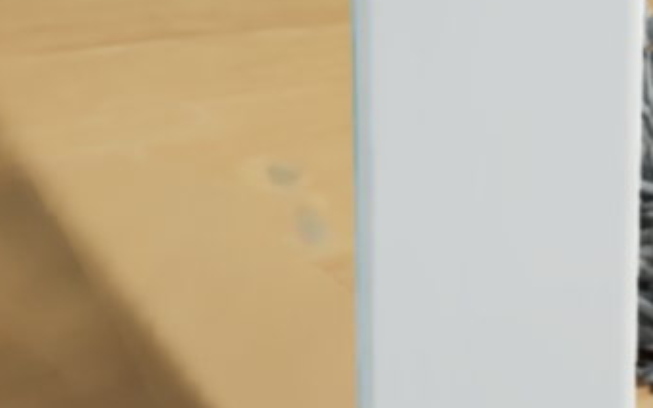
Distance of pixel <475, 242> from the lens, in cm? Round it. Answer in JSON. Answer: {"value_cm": 8}
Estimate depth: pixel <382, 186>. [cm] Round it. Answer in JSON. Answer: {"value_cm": 9}
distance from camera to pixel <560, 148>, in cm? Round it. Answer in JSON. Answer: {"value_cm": 8}
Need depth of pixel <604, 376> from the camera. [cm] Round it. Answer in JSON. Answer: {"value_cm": 8}
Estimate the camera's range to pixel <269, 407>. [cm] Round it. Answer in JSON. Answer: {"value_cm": 47}
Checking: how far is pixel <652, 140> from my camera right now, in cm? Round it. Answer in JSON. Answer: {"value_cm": 58}
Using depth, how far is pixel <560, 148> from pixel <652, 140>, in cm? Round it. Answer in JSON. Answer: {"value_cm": 53}
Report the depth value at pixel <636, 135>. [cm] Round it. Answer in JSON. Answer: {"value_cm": 8}
